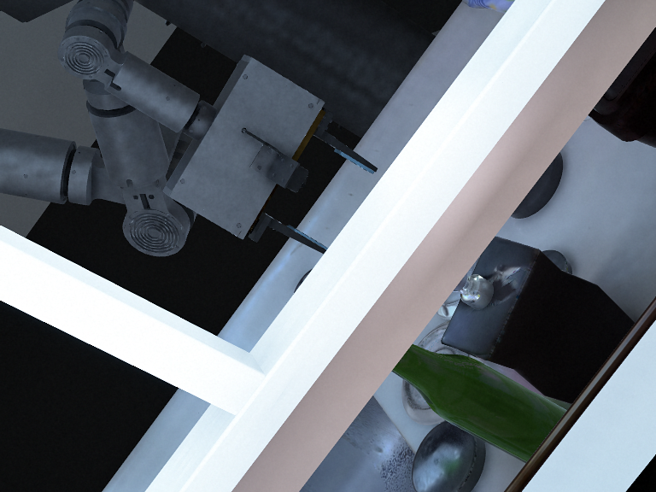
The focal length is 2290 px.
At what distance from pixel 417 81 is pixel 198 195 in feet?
1.18

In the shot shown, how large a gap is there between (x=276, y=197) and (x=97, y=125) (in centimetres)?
195.7

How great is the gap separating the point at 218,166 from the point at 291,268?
32.7 centimetres

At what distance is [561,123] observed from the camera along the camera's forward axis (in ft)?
5.41

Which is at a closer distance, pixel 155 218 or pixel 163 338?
pixel 163 338

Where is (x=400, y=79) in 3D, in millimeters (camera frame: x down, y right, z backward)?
(-201, 87, -2765)

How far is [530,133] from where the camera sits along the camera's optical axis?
5.483 feet

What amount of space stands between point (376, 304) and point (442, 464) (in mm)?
443

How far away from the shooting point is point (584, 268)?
2.13 metres

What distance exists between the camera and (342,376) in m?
1.72

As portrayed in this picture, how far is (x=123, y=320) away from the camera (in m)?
1.66

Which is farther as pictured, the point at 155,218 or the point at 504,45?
the point at 155,218

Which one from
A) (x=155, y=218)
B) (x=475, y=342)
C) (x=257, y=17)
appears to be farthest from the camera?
(x=257, y=17)

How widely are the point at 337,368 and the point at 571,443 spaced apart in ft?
1.01

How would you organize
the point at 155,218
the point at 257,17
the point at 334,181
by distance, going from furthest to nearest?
the point at 257,17 > the point at 334,181 > the point at 155,218

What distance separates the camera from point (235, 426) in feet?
5.69

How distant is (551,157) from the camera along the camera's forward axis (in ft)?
5.38

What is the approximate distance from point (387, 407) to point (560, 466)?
1.109ft

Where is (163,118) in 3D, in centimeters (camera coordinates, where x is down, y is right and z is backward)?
(-11.9, -15.3, -213.8)

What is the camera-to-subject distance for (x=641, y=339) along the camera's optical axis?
1.92m

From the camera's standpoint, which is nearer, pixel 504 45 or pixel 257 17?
pixel 504 45

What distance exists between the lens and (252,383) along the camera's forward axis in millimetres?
1725

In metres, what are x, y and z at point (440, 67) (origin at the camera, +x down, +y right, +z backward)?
(-0.188, 0.118, -2.401)
